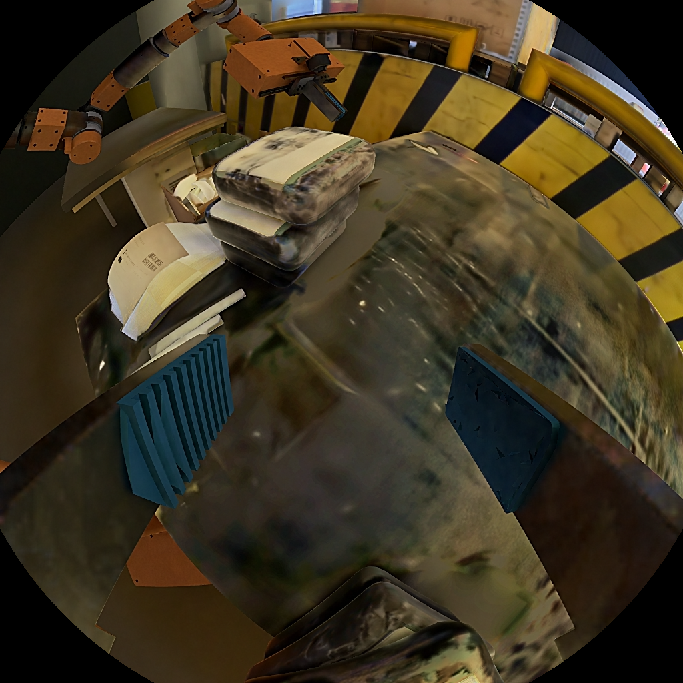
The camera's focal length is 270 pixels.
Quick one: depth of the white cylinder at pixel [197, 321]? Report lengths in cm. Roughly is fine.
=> 31 centimetres
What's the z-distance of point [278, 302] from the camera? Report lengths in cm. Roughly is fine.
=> 34 centimetres
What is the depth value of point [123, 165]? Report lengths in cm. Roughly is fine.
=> 67 centimetres
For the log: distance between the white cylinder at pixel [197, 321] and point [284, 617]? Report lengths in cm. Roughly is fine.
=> 37 centimetres
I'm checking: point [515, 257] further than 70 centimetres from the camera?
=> no
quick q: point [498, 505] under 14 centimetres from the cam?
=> no
